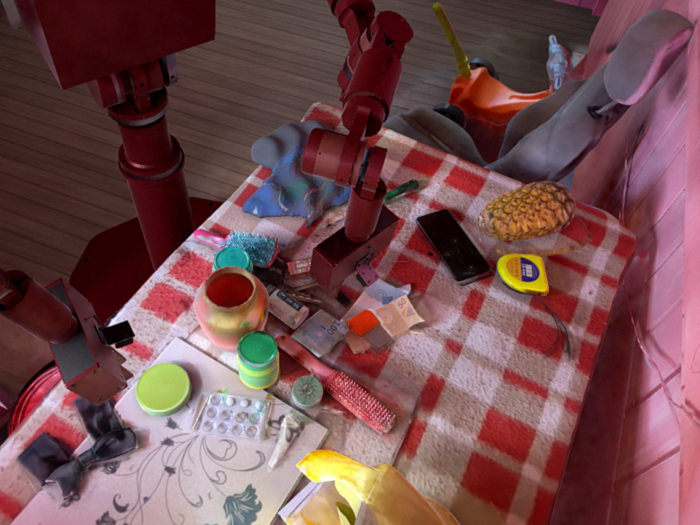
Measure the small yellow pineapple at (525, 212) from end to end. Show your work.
Real size ~ 18.6 cm
Endpoints: (477, 226), (575, 199)
Size in pixels = sqrt((575 - 477)**2 + (226 - 199)**2) = 102 px
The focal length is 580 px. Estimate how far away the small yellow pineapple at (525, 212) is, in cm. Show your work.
Distance = focal length * real size / size in pixels = 580 * 18.6 / 102 = 105.8 cm
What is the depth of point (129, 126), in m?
1.226
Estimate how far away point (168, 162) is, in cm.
125.6
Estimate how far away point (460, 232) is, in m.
1.121
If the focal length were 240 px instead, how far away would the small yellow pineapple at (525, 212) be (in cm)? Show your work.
Distance = focal length * real size / size in pixels = 240 * 18.6 / 102 = 43.8 cm
